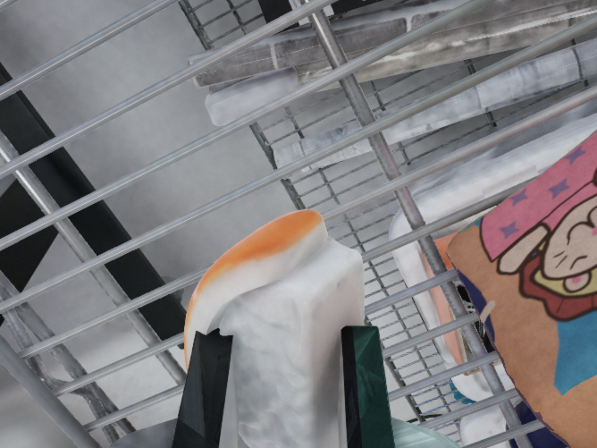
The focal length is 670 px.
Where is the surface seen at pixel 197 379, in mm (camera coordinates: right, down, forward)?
(-18, 27, 117)

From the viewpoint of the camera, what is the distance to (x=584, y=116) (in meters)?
0.712

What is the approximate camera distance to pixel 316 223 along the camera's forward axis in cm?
12.8

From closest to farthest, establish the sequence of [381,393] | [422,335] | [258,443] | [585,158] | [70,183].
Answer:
[381,393], [258,443], [585,158], [422,335], [70,183]

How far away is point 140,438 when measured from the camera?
0.109 m

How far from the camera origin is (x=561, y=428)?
0.151 m

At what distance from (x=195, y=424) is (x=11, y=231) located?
0.689 meters

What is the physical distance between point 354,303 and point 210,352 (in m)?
0.030

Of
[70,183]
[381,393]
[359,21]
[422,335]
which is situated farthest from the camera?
[70,183]

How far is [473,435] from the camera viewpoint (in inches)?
32.50

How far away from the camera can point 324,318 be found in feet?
0.400

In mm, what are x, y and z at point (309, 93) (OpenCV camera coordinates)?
(3, -38, 197)

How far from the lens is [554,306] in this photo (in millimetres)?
163

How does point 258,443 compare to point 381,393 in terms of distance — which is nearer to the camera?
point 381,393

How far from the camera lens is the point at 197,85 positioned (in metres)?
0.744

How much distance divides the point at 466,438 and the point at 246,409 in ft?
2.494

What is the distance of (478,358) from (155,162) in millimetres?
135

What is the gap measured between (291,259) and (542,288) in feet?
0.264

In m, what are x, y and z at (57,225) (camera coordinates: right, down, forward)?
(-0.079, 0.001, 0.220)

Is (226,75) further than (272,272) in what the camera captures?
Yes

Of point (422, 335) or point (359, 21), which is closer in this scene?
point (422, 335)

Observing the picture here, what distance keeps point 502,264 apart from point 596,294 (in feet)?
0.118

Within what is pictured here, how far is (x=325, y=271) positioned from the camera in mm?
122
